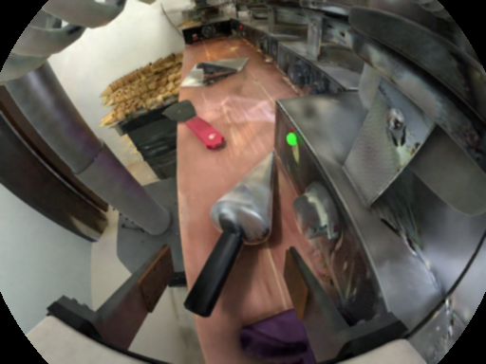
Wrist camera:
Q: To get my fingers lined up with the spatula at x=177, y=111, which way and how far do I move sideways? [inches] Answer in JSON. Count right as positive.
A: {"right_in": -5.1}
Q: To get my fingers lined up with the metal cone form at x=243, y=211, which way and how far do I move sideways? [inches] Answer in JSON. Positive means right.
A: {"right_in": 0.5}
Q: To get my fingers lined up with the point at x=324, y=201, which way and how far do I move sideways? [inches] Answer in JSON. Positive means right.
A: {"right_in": 2.9}
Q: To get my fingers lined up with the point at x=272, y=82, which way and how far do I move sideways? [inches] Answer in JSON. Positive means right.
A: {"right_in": 3.4}
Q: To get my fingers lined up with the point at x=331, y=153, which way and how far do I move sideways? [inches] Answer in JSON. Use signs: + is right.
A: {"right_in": 3.4}
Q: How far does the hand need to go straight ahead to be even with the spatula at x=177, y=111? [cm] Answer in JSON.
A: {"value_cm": 26.1}
